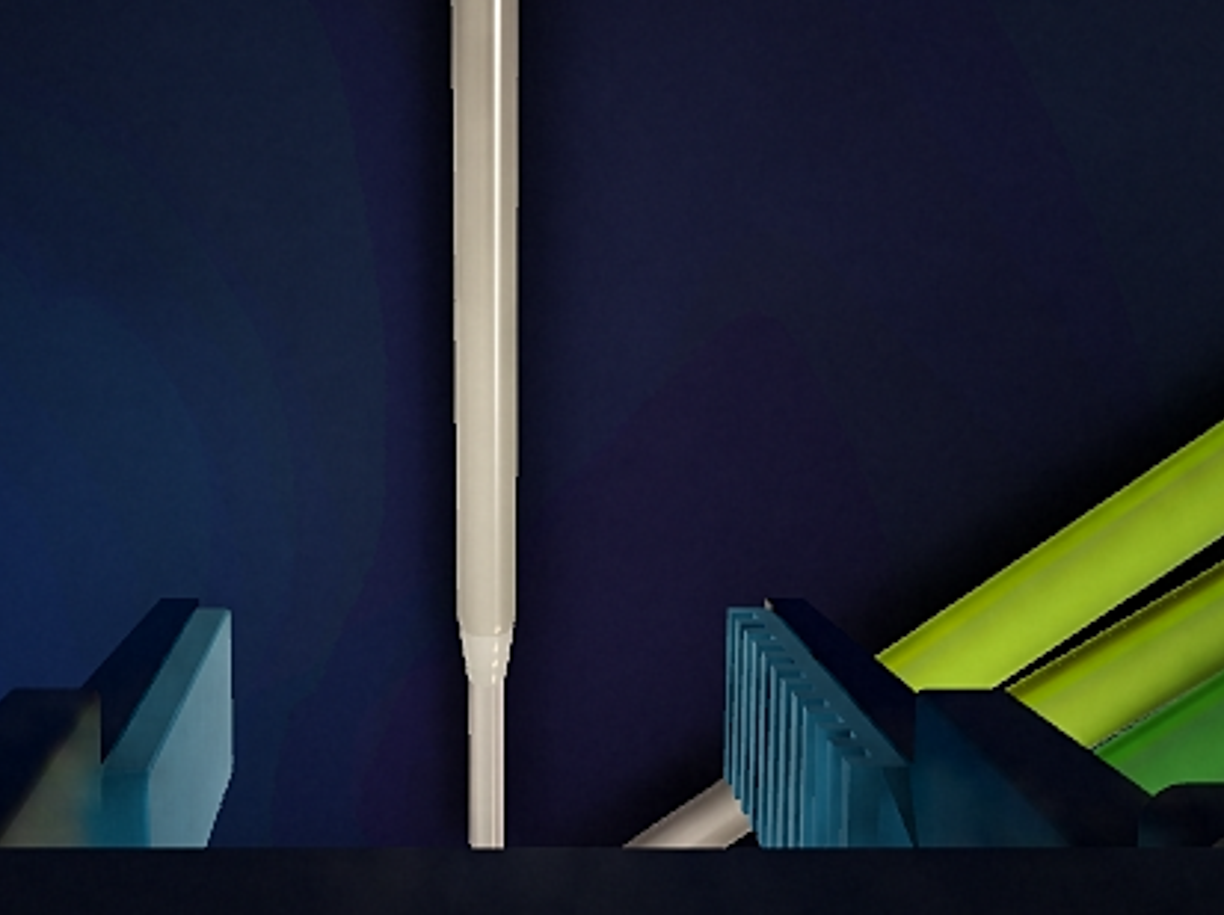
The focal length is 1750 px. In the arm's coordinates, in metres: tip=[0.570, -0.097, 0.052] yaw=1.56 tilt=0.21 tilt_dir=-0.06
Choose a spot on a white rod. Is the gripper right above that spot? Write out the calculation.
White rod: at (478, 102)
Where the gripper would land: (470, 441)
Error right in the picture ~ 0.001 m
Error up in the picture ~ 0.044 m
Picture right, in the arm's axes = (cos(yaw), sin(yaw)) = (cos(1.56), sin(1.56)) = (0.011, 1.000)
Picture up, in the arm's axes = (-sin(yaw), cos(yaw)) = (-1.000, 0.011)
Move = error right * picture right + error up * picture up = 0.001 * (0.011, 1.000) + 0.044 * (-1.000, 0.011) = (-0.044, 0.001) m
Goal = tip + move = (0.570, -0.097) + (-0.044, 0.001) = (0.526, -0.096) m
Distance to move = sqrt((-0.044)**2 + 0.001**2) = 0.044 m
Lined up (within 0.02 m)? 0.044 >= 0.02, so no
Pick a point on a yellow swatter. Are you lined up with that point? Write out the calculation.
Yellow swatter: at (1059, 567)
Where the gripper would land: (470, 441)
Error right in the picture ~ 0.077 m
Error up in the picture ~ -0.016 m
Picture right, in the arm's axes = (cos(yaw), sin(yaw)) = (cos(1.56), sin(1.56)) = (0.011, 1.000)
Picture up, in the arm's axes = (-sin(yaw), cos(yaw)) = (-1.000, 0.011)
Move = error right * picture right + error up * picture up = 0.077 * (0.011, 1.000) + (-0.016) * (-1.000, 0.011) = (0.017, 0.077) m
Goal = tip + move = (0.570, -0.097) + (0.017, 0.077) = (0.587, -0.020) m
Distance to move = sqrt(0.017**2 + 0.077**2) = 0.079 m
Lined up (within 0.02 m)? 0.079 >= 0.02, so no
